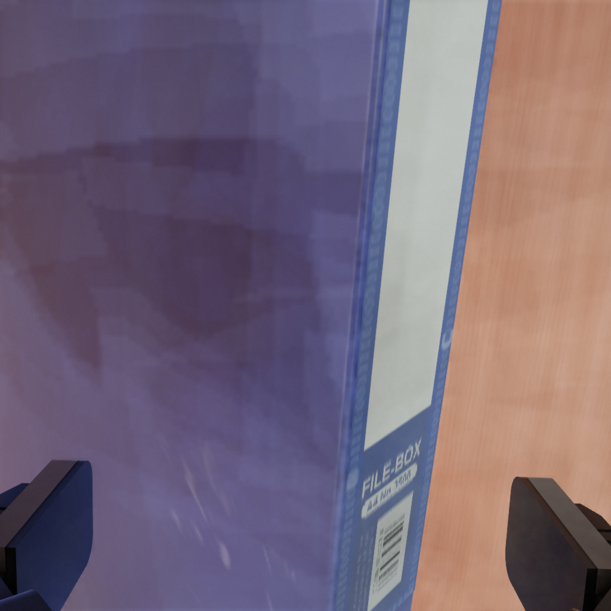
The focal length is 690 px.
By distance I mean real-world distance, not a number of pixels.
A straight line from the spot at pixel (475, 326) to the spot at pixel (63, 266) would be 0.49 m long.
The vector from the spot at pixel (157, 466) to the spot at pixel (184, 197) has a length of 0.07 m.
Measured from the camera, the closer of the spot at pixel (157, 466) and the spot at pixel (184, 197) is the spot at pixel (184, 197).
The depth of the spot at pixel (63, 266) is 0.18 m.
Between the spot at pixel (269, 425) and the spot at pixel (116, 89), the distance is 0.08 m.
